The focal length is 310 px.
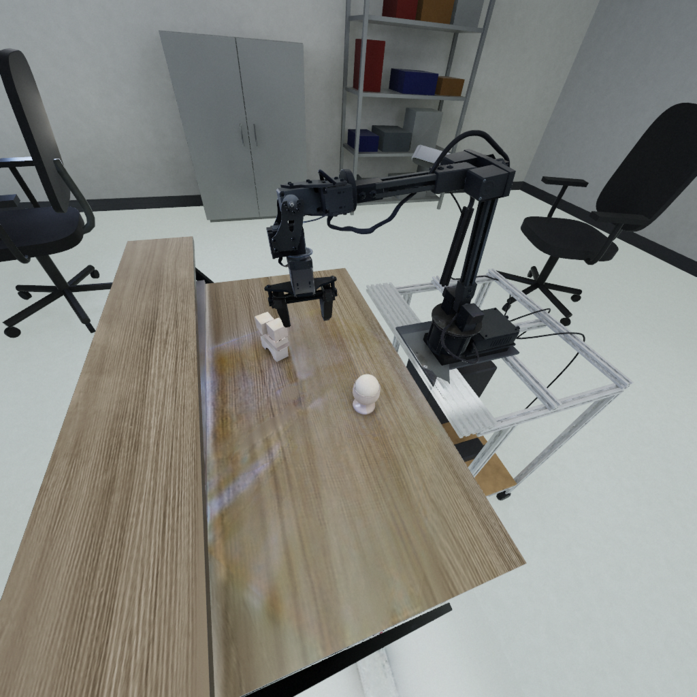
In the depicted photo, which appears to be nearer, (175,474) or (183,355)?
(175,474)

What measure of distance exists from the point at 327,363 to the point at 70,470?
1.405 ft

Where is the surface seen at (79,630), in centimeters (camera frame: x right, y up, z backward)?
(-21.9, -23.1, -25.2)

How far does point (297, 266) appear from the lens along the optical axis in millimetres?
389

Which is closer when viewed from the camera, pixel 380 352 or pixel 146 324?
pixel 146 324

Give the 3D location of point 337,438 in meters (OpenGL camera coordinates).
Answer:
(-0.020, -0.157, -0.538)

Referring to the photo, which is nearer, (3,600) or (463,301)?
(3,600)

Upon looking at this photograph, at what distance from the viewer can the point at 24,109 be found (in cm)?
114.7

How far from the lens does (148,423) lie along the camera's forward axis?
15.27 inches

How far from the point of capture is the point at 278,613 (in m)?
0.369

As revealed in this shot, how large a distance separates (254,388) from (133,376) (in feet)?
0.685

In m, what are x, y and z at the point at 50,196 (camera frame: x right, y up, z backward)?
(-1.278, 0.652, -1.323)

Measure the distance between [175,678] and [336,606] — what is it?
194 mm

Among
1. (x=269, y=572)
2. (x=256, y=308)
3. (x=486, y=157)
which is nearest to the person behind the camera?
(x=269, y=572)

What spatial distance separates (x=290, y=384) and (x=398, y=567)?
13.80 inches

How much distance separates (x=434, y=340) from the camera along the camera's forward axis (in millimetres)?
670

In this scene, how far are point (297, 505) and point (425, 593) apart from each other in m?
0.201

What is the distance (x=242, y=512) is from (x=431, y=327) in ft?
1.618

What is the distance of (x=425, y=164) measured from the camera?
1.954 ft

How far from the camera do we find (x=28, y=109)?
119.6 cm

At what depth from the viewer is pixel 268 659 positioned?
34.1 cm

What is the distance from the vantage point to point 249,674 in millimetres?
333

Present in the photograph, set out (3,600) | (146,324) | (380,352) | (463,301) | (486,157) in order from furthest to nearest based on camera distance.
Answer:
(380,352) > (463,301) > (146,324) > (486,157) > (3,600)
